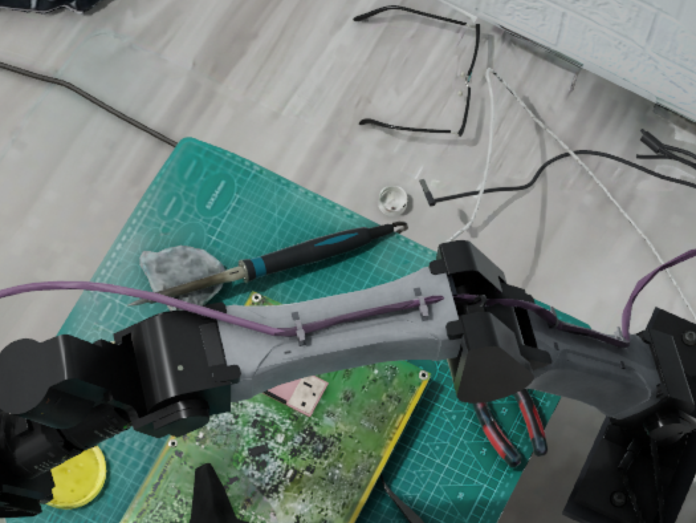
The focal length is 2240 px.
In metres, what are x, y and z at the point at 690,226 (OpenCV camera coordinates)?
(0.374, -0.038, 2.447)

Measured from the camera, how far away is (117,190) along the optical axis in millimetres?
2436

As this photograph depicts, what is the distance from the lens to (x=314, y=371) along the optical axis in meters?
1.704

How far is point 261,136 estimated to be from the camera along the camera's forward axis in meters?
2.468

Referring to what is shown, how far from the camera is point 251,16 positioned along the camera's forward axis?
2526 millimetres

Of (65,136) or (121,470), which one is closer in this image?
(121,470)

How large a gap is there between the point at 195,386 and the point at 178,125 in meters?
0.852

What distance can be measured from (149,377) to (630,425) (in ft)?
1.655

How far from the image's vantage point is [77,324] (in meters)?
2.126

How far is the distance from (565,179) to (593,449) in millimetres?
467

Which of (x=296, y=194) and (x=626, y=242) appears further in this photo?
(x=626, y=242)

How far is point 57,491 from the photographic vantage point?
205.2 cm

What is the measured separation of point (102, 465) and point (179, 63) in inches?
23.56

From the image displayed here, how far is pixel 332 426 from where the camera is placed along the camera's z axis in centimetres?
205.7

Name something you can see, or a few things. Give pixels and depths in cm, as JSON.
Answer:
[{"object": "small round container", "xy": [398, 195], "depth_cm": 244.4}, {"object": "eyeglasses", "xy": [477, 27], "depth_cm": 249.2}]

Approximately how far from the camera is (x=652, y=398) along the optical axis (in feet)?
6.317

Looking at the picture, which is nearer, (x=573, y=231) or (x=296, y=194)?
(x=296, y=194)

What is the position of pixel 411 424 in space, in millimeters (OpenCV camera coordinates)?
(59, 151, 2091)
